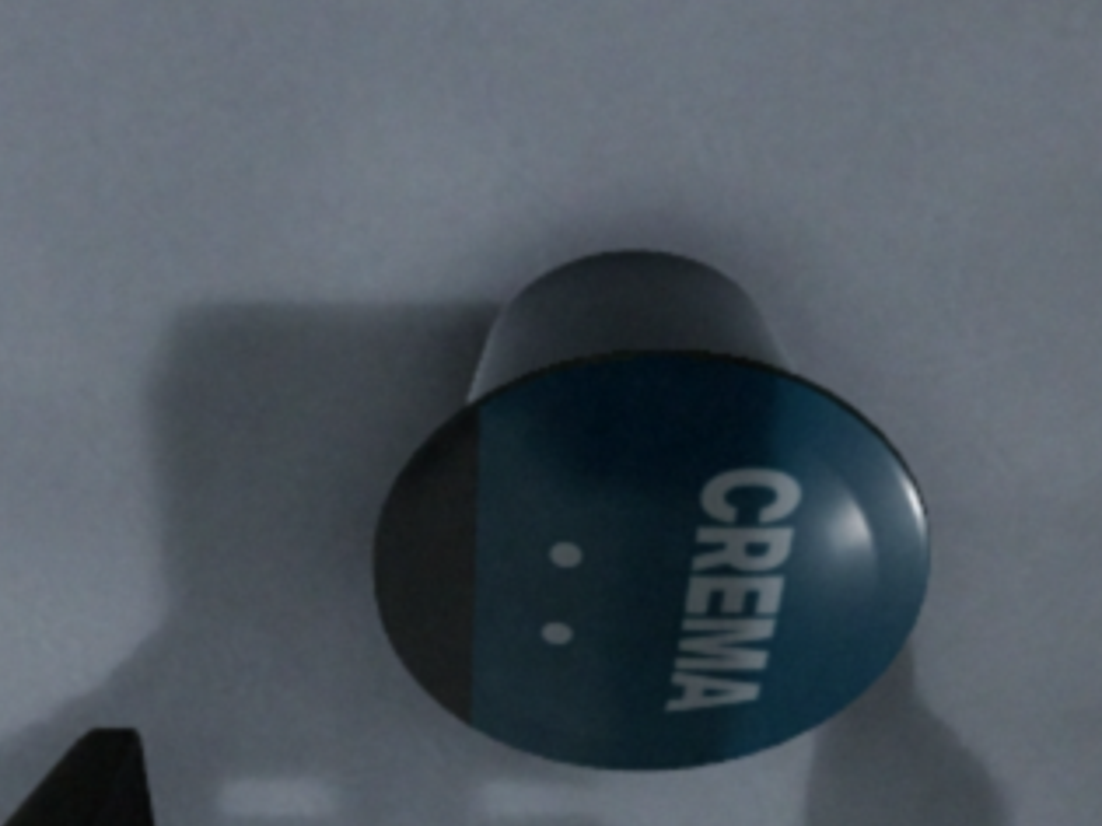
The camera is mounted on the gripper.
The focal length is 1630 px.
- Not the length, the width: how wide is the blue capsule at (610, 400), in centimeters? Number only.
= 3.6
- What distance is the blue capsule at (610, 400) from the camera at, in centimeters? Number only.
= 10.5
